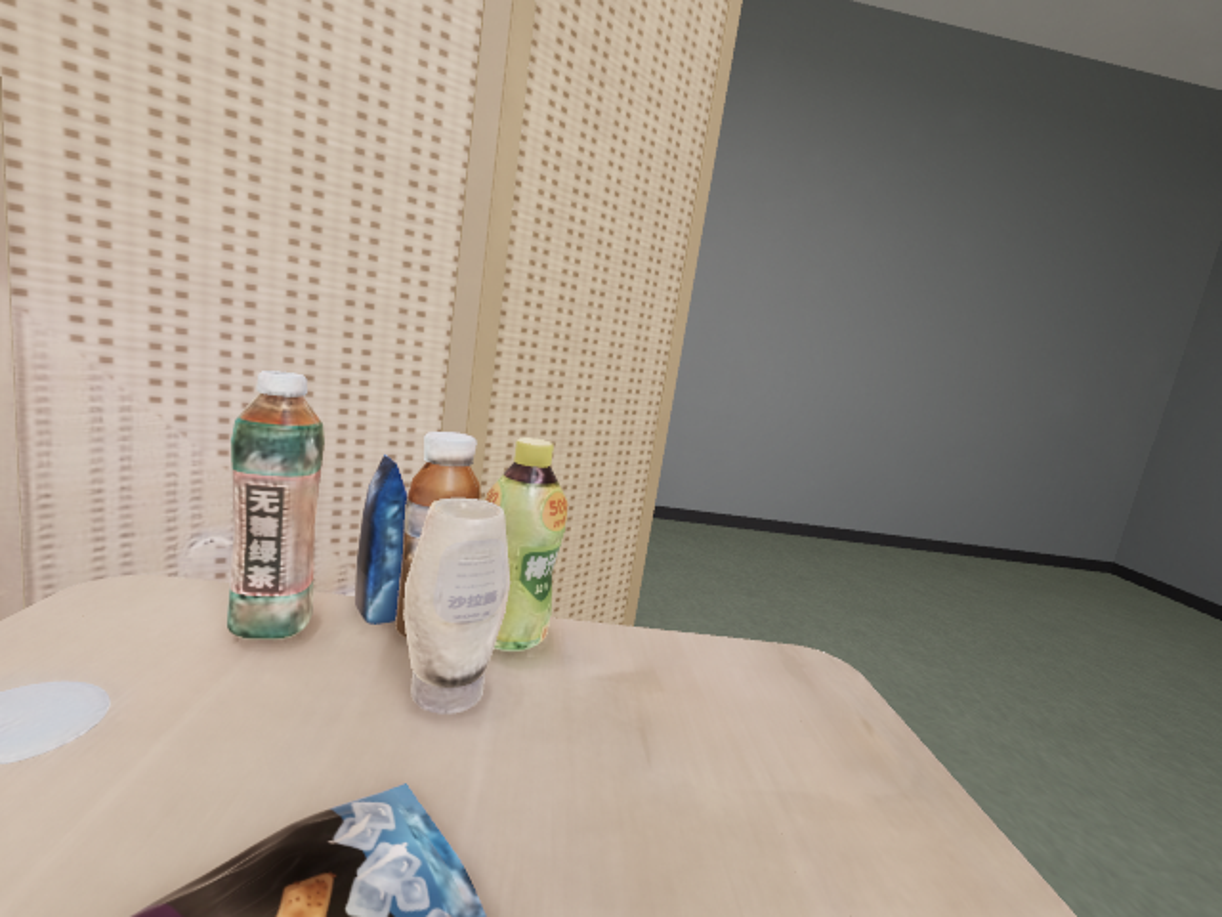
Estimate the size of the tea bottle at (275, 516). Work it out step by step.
True size ≈ 18.8 cm
Endpoints: (273, 639), (278, 395)
Size in pixels = √((278 - 273)² + (639 - 395)²) = 244 px
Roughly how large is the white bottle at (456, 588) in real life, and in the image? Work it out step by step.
True size ≈ 12.8 cm
Endpoints: (450, 687), (462, 498)
Size in pixels = √((462 - 450)² + (687 - 498)²) = 189 px
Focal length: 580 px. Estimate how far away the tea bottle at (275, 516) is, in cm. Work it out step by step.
Distance from the camera = focal length · true size / size in pixels = 580 · 18.8 / 244 = 44.7 cm
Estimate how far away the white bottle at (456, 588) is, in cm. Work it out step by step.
Distance from the camera = focal length · true size / size in pixels = 580 · 12.8 / 189 = 39.3 cm
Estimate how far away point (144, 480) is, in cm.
64.0
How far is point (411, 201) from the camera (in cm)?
71.2
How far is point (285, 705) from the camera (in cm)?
38.6
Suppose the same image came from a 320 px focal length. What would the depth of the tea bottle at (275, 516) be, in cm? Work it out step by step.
Distance from the camera = focal length · true size / size in pixels = 320 · 18.8 / 244 = 24.7 cm
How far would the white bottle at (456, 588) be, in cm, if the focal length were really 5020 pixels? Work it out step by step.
Distance from the camera = focal length · true size / size in pixels = 5020 · 12.8 / 189 = 340.0 cm
